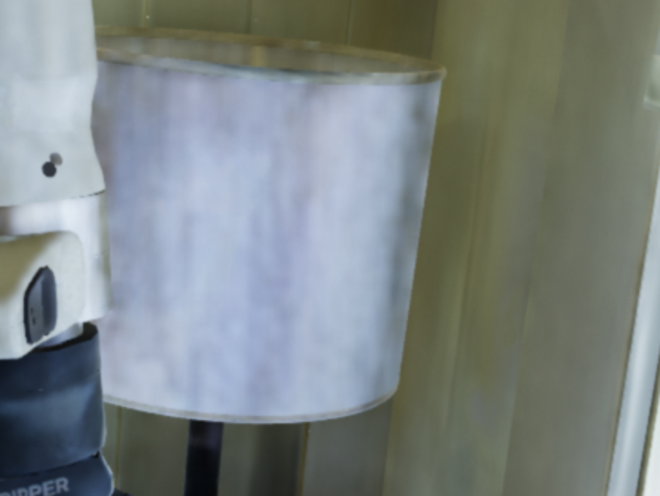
Of the spot at pixel 475,268 and the spot at pixel 208,318, is the latter farther from the camera? Return a boolean.
=> False
camera to the spot at pixel 95,373 distance pls
=> About 526 mm.
Q: distance between the spot at pixel 487,219 and the spot at pixel 635,115?
=> About 274 mm.
How far back is the spot at pixel 450,293 relative to the spot at pixel 635,115, as seen by the camera?
=> About 335 mm.
